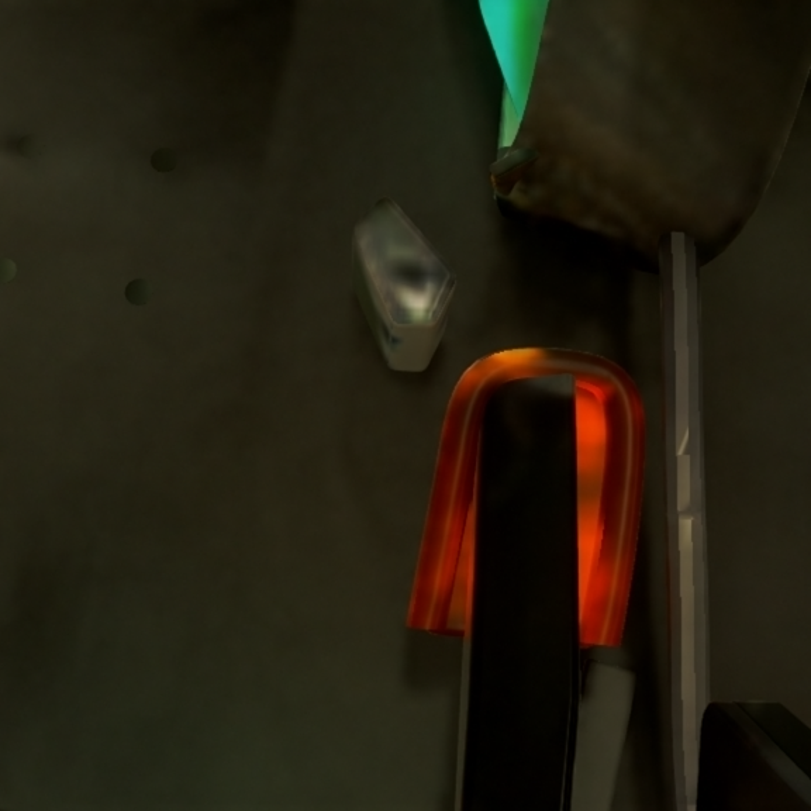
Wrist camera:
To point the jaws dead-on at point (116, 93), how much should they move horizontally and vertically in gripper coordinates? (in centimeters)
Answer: 2.9 cm to the left, then 8.2 cm up
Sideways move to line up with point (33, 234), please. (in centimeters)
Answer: 4.3 cm to the left
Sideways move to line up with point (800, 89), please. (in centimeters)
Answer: 6.4 cm to the right
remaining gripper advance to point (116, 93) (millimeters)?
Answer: 99 mm
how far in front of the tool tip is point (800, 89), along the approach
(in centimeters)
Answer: 2.2 cm
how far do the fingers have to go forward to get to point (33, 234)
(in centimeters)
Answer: 8.7 cm
